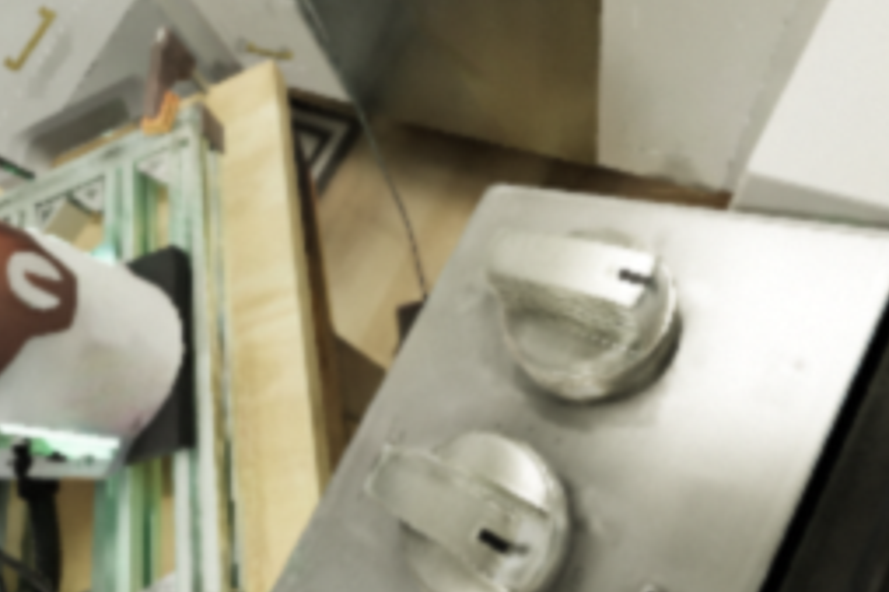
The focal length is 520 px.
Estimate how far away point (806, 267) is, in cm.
14.3
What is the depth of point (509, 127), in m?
1.067
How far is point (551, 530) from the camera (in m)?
0.135
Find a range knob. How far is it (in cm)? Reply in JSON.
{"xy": [509, 537], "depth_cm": 11.8}
